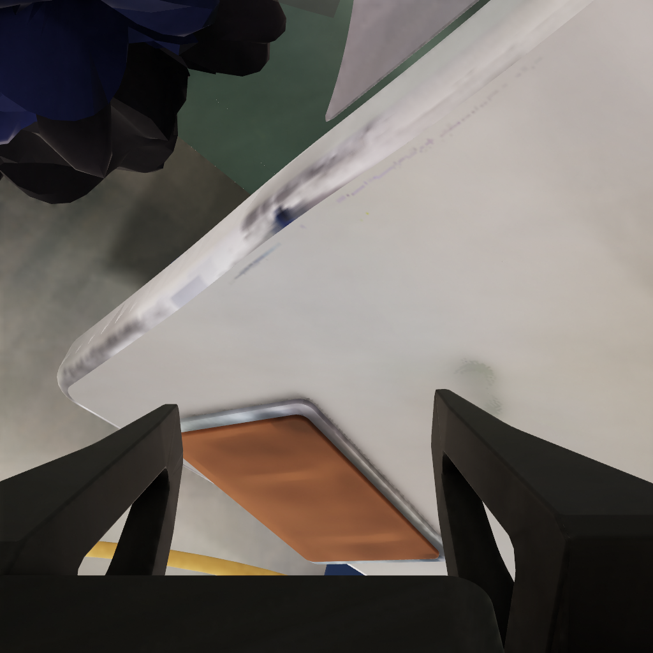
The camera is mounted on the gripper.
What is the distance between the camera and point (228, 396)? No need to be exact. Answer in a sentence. In this image, the depth of point (228, 396) is roughly 22 in.
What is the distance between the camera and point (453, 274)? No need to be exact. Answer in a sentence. In this image, the depth of point (453, 274) is roughly 16 in.
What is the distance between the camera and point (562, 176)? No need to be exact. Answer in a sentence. In this image, the depth of point (562, 176) is roughly 14 in.
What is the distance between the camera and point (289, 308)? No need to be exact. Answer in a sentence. In this image, the depth of point (289, 308) is roughly 18 in.
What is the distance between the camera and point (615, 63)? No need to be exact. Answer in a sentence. In this image, the depth of point (615, 63) is roughly 12 in.
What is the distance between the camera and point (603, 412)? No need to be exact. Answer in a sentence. In this image, the depth of point (603, 412) is roughly 18 in.
